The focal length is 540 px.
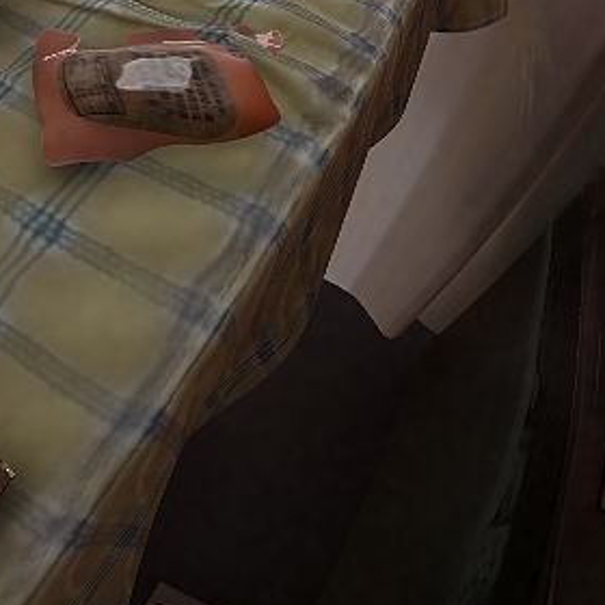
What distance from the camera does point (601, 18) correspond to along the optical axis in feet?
1.04

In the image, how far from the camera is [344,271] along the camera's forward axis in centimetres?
79.4

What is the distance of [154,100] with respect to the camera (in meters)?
0.14

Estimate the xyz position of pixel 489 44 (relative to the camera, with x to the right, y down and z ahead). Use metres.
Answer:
(0.164, -0.209, 0.406)

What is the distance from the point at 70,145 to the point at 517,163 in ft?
1.38

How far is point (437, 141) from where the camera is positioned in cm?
51.7

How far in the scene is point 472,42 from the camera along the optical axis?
1.356ft

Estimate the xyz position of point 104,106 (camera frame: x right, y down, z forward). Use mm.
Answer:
(-53, -51, 132)

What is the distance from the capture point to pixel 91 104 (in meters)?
0.13

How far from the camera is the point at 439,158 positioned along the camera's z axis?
1.744ft

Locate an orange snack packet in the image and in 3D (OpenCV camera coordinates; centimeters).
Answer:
(150,100), at (-4.1, -5.4, 13.6)

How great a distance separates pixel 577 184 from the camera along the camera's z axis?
504 mm
